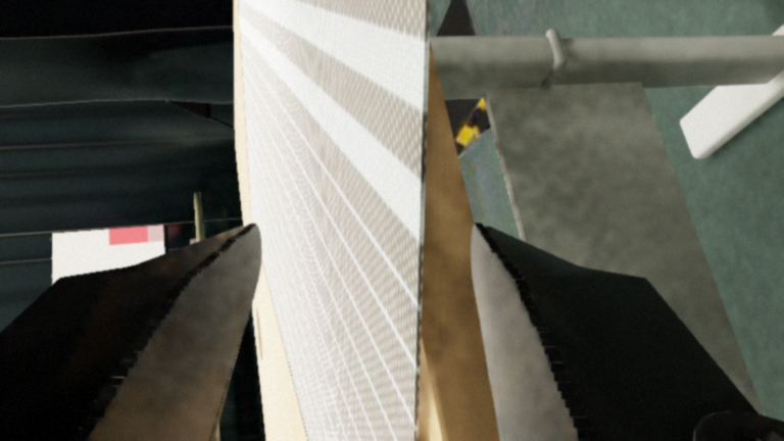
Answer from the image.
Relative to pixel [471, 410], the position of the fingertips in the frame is higher.
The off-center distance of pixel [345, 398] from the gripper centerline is 0.010 meters left.
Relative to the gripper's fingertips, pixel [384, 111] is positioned 0.002 meters right, 0.012 meters up and 0.039 meters forward.
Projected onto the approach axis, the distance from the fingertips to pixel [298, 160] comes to 0.159 meters.
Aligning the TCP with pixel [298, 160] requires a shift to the left.
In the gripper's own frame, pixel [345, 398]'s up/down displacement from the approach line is 0.080 meters down.
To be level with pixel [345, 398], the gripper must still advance 0.079 meters.
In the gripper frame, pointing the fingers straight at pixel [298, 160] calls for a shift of 0.032 meters left and 0.029 meters down.
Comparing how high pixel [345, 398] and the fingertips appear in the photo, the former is lower.
